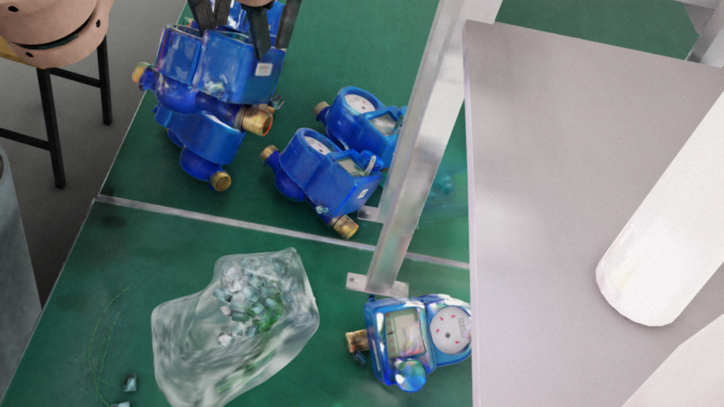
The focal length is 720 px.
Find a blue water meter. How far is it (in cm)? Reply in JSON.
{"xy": [393, 329], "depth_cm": 91.6}
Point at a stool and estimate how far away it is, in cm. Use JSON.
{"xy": [9, 55], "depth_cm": 174.5}
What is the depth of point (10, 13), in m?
0.41
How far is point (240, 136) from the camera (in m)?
1.11
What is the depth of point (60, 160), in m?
2.00
